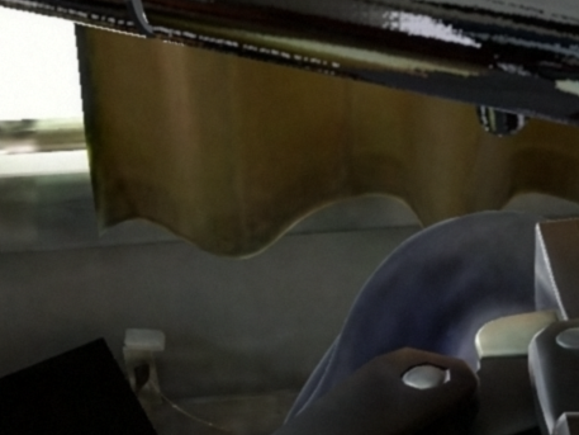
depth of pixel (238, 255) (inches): 57
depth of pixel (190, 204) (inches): 56
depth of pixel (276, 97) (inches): 53
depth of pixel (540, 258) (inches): 6
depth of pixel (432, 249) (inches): 10
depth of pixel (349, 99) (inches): 56
